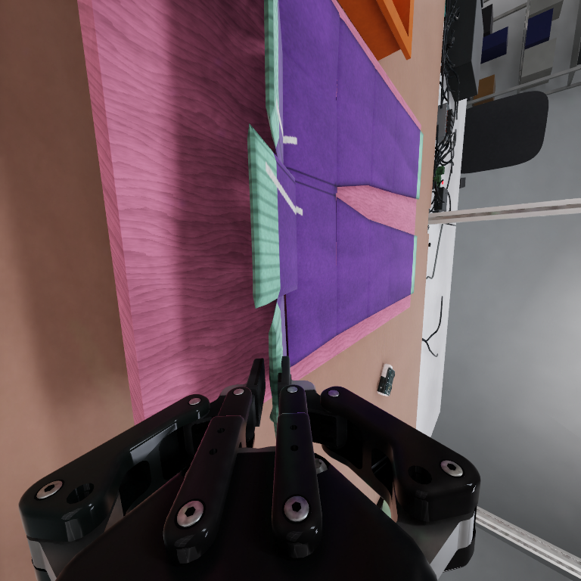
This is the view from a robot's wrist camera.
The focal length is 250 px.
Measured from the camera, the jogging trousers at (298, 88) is 0.197 m away.
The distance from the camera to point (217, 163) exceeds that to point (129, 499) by 0.069 m.
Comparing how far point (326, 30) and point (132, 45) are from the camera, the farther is point (326, 30).
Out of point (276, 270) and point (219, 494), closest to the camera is point (219, 494).
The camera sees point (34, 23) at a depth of 0.144 m.
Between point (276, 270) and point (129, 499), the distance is 0.116 m.
